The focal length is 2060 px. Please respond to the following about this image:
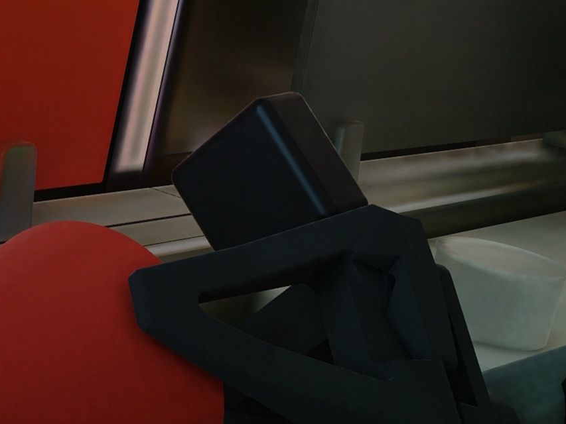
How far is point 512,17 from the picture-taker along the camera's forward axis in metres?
2.228

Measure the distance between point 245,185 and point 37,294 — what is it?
0.456ft

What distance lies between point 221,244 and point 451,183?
5.155 ft

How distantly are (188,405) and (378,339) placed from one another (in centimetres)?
5.3

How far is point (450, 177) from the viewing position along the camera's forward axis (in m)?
2.139

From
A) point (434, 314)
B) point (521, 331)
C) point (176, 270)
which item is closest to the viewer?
point (176, 270)

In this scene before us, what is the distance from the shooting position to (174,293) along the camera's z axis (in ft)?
1.492

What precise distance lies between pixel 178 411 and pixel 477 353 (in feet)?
3.986

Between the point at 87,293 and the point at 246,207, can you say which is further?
the point at 246,207

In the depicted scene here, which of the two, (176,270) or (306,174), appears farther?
(306,174)

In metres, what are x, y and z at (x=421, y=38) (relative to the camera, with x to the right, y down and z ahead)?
(0.137, -0.173, 2.040)

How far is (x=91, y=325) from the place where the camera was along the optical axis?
444 millimetres

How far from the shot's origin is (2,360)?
0.425 metres

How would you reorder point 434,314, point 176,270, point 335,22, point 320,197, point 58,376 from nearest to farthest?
point 58,376 < point 176,270 < point 434,314 < point 320,197 < point 335,22

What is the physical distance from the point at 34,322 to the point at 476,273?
1.259 meters

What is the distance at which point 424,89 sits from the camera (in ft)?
6.823

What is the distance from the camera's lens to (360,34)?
1920 millimetres

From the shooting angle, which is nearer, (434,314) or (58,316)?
(58,316)

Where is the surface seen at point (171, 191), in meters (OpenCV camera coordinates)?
(-0.095, -0.017, 1.751)

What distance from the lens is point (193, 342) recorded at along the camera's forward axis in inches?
17.71

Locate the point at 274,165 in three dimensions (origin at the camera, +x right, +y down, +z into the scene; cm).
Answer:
(-0.2, -1.3, 56.8)

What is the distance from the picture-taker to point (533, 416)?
1.868ft

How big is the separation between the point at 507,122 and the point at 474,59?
5.98 inches
